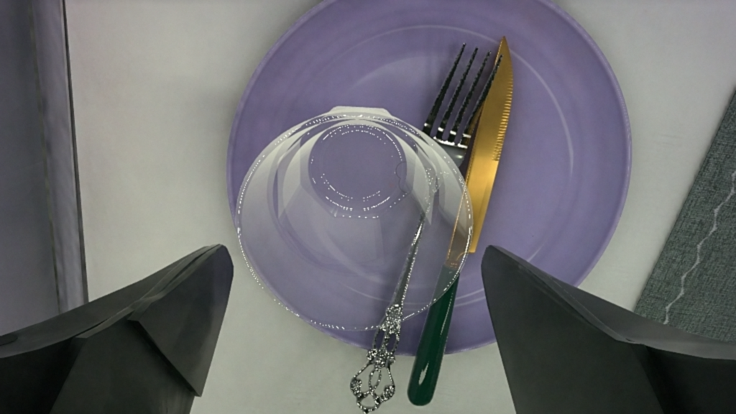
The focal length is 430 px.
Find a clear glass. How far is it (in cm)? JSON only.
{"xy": [325, 251], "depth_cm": 19.7}
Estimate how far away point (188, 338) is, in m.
0.116
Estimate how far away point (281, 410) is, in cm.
30.0
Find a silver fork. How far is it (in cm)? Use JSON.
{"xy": [449, 147], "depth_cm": 22.8}
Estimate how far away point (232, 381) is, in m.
0.291
